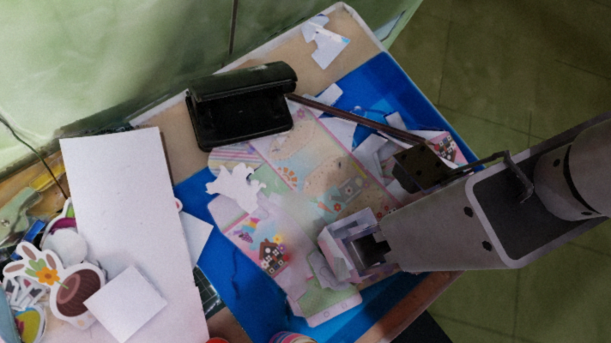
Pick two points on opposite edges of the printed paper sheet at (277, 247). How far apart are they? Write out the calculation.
True span ≈ 16.3 cm
Edges: (231, 198), (340, 313)
Apparent span = √((340 − 231)² + (313 − 198)²) = 158 px
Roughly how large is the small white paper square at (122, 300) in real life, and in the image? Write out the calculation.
True span ≈ 4.9 cm
Edges: (107, 283), (143, 323)
Apparent span = √((143 − 107)² + (323 − 283)²) = 54 px
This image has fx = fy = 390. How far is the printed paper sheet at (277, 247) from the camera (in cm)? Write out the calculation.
Depth = focal length × true span ÷ apparent span = 390 × 16.3 ÷ 158 = 40.2 cm
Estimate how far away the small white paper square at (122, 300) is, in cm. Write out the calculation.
Depth = focal length × true span ÷ apparent span = 390 × 4.9 ÷ 54 = 35.4 cm
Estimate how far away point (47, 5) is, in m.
0.26
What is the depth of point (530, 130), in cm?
178.7
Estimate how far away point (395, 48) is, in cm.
178.6
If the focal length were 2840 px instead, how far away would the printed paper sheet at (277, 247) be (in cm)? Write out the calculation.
Depth = focal length × true span ÷ apparent span = 2840 × 16.3 ÷ 158 = 293.0 cm
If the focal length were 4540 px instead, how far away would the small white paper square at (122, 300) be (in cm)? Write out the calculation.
Depth = focal length × true span ÷ apparent span = 4540 × 4.9 ÷ 54 = 412.0 cm
